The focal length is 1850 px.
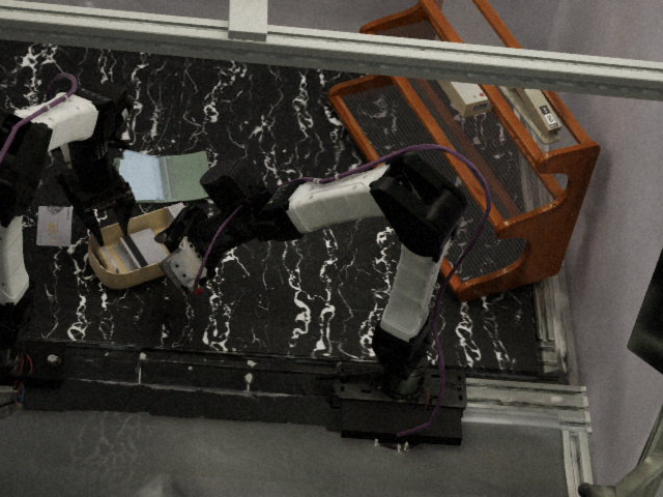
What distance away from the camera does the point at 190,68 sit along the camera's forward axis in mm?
3261

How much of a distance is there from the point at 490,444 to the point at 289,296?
1.325 feet

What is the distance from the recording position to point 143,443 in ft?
8.91

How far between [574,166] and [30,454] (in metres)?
0.92

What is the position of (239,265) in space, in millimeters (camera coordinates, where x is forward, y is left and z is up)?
(2970, 147, -27)

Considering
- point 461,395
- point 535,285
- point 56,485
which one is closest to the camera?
point 56,485

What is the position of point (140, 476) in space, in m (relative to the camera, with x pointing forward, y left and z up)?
(2.677, 0.277, -0.331)

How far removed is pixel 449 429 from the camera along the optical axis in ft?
9.12

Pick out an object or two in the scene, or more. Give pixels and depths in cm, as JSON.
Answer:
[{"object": "vip card", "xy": [52, 229], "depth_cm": 297.0}]

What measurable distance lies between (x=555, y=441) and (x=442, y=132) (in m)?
0.54

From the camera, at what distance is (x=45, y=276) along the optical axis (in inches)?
114.33

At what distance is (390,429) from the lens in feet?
9.07

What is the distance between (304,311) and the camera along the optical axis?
292.3 cm

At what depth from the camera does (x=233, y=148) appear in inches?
123.76

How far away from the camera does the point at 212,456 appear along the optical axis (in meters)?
2.72

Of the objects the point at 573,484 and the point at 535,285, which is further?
the point at 535,285

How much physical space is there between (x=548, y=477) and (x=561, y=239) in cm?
41.0

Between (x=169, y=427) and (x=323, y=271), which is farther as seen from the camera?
(x=323, y=271)
